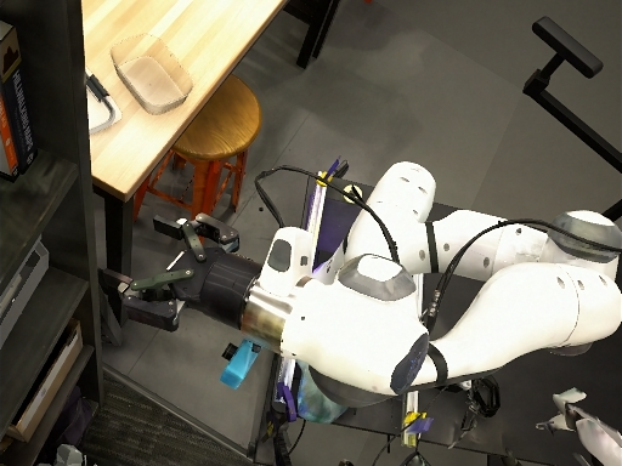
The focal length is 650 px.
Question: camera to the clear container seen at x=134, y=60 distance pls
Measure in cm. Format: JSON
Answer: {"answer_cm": 151}

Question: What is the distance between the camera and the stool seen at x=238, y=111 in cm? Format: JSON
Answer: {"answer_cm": 192}

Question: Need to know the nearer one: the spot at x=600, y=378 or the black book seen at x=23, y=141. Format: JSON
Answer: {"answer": "black book seen at x=23, y=141"}

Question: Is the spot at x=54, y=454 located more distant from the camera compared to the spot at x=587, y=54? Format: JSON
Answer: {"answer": true}

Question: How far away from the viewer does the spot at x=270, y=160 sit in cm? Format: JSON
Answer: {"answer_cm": 265}

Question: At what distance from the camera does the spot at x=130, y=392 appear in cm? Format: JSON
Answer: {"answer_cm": 210}

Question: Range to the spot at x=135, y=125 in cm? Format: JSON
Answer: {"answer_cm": 143}

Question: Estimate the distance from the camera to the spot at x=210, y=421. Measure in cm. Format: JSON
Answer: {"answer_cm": 213}

